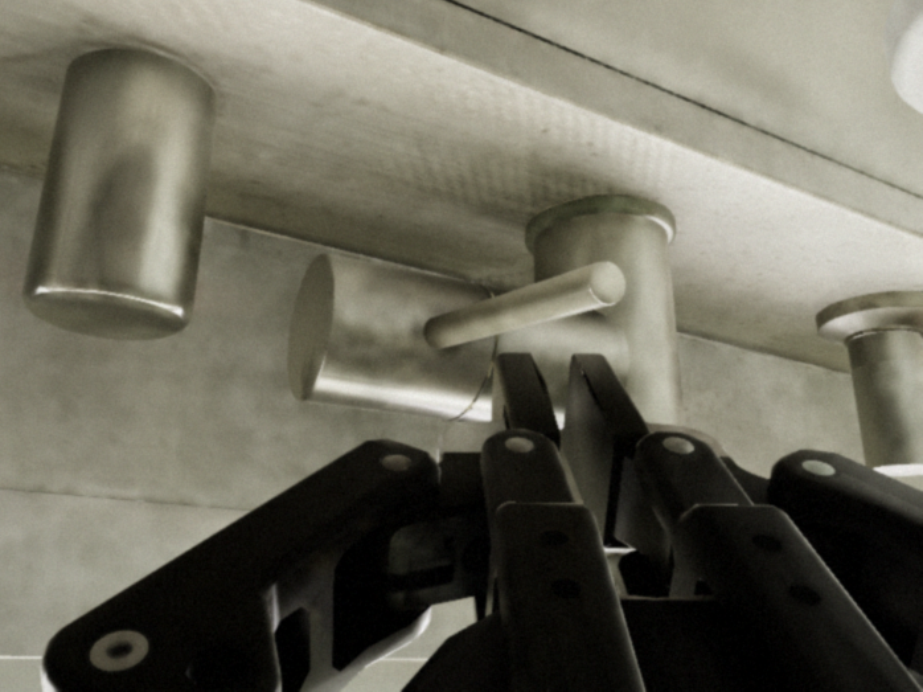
<question>how long is the thing, the steel air gap cap located at (163, 135)
Answer in metres. Leave out the unit.</question>
<answer>0.075</answer>
<question>what is distance of the steel air gap cap located at (163, 135) to the camera
Answer in metres. Leave out the unit.</question>
<answer>0.216</answer>
